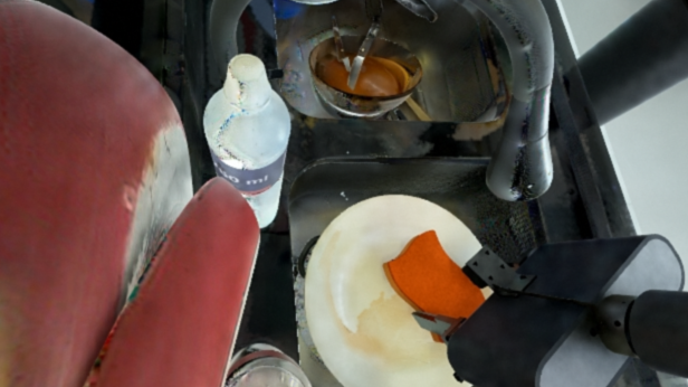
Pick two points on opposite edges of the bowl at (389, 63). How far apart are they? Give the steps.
True span ≈ 18.6 cm
Edge pixels: (311, 75), (421, 75)
Span in the image = 421 - 311 = 110 px
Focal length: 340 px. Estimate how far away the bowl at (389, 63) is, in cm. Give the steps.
Depth = focal length × true span / span in the image = 340 × 18.6 / 110 = 57.5 cm
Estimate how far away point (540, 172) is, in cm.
25.1
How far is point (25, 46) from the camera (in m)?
0.064
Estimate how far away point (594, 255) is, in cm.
25.4
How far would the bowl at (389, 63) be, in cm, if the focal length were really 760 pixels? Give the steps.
Depth = focal length × true span / span in the image = 760 × 18.6 / 110 = 128.5 cm
